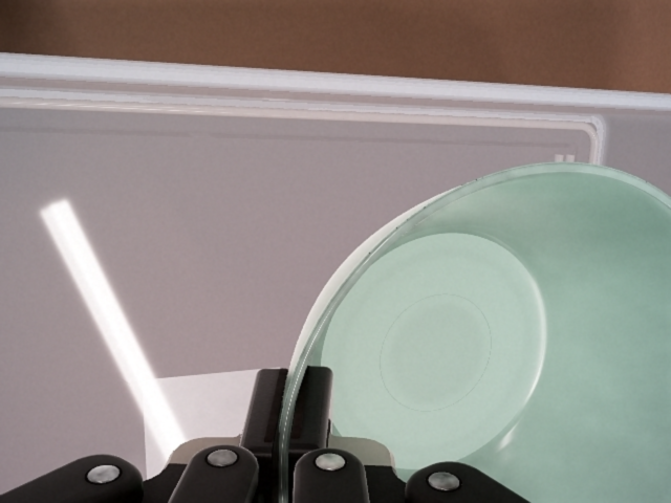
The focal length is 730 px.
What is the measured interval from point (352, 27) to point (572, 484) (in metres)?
0.16

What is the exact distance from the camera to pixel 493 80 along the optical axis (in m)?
0.26

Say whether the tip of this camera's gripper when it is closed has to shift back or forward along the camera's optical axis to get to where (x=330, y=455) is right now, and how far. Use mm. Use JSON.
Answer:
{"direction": "back", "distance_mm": 45}

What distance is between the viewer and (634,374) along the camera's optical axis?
203 millimetres

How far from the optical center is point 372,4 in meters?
0.24

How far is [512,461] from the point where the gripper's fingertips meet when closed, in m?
0.08

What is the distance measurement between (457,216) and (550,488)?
0.09 metres

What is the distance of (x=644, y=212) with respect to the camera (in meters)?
0.17

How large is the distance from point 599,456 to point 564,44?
0.15 m

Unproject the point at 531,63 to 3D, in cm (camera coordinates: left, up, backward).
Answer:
(-7.1, 6.8, -26.2)

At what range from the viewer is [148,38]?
0.22 metres

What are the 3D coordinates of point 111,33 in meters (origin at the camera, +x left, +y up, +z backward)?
(0.066, 0.064, -0.214)

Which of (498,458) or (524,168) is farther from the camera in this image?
(498,458)

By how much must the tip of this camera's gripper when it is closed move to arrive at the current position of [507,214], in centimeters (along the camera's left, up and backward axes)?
(-5.5, 4.6, -2.4)

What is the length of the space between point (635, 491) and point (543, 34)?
0.16 metres

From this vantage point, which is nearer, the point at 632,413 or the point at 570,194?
the point at 570,194

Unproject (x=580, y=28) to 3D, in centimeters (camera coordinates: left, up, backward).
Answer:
(-9.0, 8.2, -26.6)

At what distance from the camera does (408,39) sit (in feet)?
0.80

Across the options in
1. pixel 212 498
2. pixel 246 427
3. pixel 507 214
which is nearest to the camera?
pixel 212 498

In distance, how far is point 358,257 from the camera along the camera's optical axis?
149mm

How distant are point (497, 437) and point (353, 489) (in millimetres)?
118

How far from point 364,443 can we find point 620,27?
20.7 cm

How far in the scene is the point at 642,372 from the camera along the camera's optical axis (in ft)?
0.66

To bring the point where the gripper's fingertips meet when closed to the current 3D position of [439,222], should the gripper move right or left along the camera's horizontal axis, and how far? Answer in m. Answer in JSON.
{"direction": "right", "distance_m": 0.037}

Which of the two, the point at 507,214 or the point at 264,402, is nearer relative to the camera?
the point at 264,402

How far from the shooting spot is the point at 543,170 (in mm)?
149

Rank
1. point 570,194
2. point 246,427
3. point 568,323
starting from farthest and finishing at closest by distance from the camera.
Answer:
point 568,323
point 570,194
point 246,427
